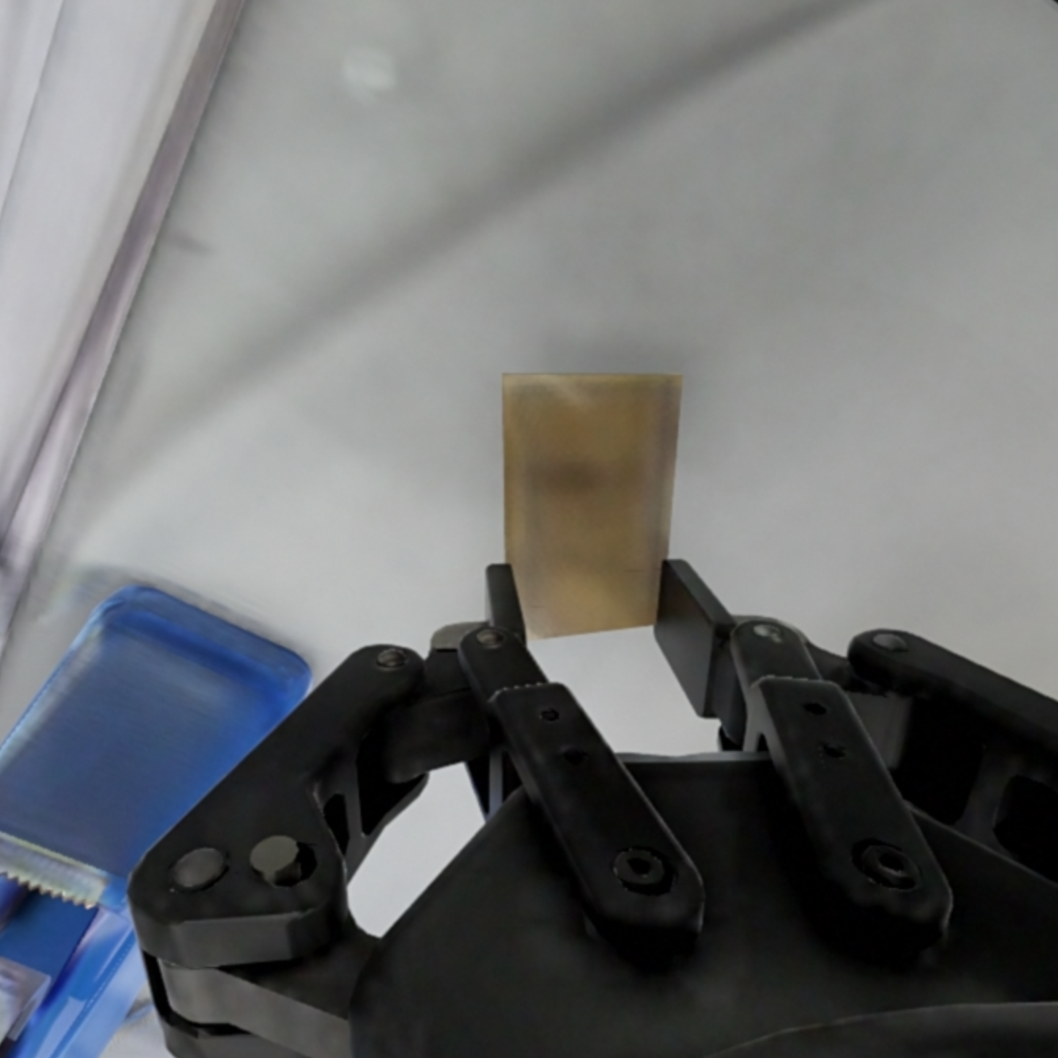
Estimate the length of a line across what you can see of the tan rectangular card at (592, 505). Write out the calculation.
Actual size: about 6.4 cm
Edges: (592, 373), (592, 632)
Apparent size = 632 - 373 = 259 px
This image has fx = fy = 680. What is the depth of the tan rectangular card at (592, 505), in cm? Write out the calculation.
Distance = focal length * actual size / apparent size = 680 * 6.4 / 259 = 16.8 cm
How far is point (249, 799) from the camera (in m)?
0.09
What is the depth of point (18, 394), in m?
0.19
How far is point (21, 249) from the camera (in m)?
0.18
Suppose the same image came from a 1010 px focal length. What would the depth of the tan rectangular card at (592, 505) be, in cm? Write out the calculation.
Distance = focal length * actual size / apparent size = 1010 * 6.4 / 259 = 25.0 cm
